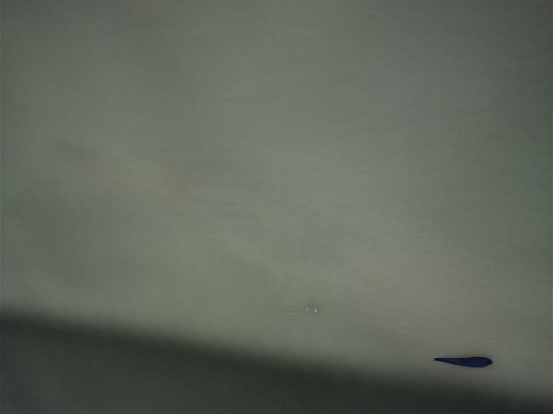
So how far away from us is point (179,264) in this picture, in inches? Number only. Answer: 28.8
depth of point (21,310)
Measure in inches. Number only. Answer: 36.5
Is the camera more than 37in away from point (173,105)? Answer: No
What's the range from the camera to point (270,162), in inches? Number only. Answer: 22.6
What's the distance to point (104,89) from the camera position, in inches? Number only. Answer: 22.2
